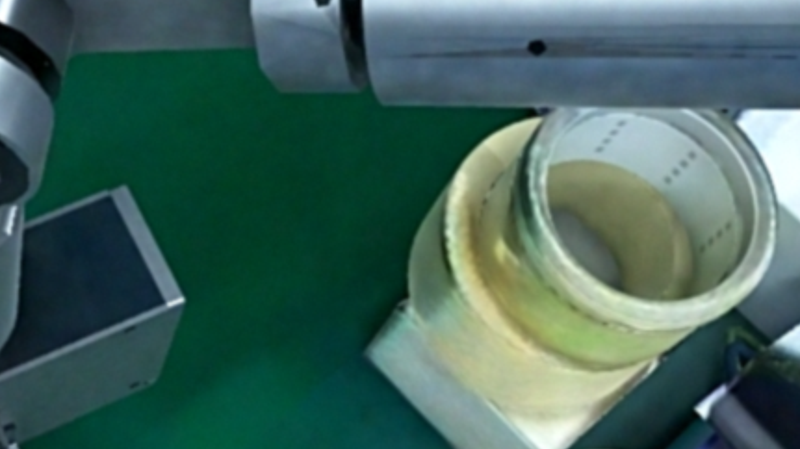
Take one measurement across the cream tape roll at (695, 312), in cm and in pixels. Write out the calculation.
Physical span ~ 9.5 cm
Edge pixels: (516, 220), (777, 220)
Apparent span = 777 - 516 = 261 px
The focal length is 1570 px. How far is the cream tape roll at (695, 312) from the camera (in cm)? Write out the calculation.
Depth = focal length * physical span / apparent span = 1570 * 9.5 / 261 = 57.1 cm
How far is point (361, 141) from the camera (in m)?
0.72
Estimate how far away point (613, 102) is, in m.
0.31
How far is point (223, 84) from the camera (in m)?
0.72
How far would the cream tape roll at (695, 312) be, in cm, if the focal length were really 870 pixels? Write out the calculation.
Depth = focal length * physical span / apparent span = 870 * 9.5 / 261 = 31.7 cm
